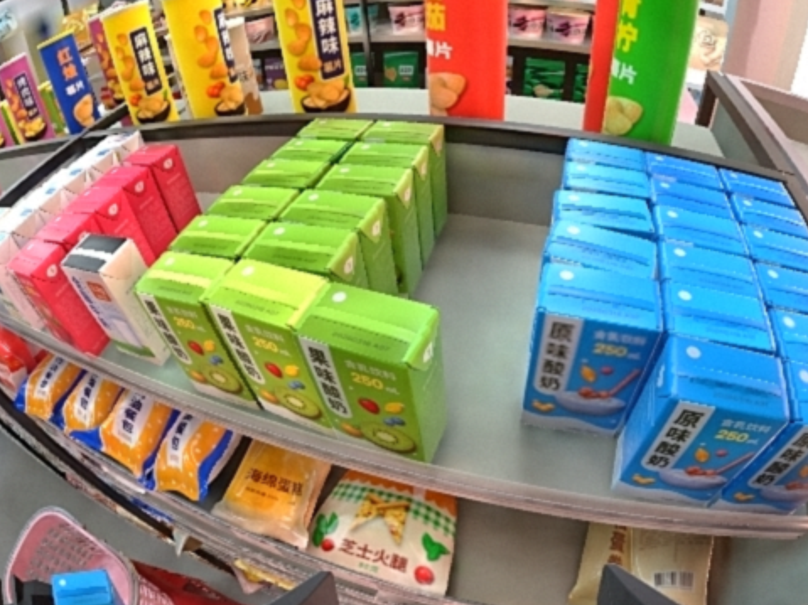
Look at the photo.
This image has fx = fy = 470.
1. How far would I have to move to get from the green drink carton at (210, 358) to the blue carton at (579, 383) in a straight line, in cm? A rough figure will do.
23
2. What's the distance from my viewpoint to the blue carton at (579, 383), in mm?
254
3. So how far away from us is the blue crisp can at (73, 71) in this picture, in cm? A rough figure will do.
50
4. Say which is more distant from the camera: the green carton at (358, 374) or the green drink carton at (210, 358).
green drink carton
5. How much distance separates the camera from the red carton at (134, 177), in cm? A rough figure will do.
35
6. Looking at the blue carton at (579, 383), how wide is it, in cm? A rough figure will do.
6
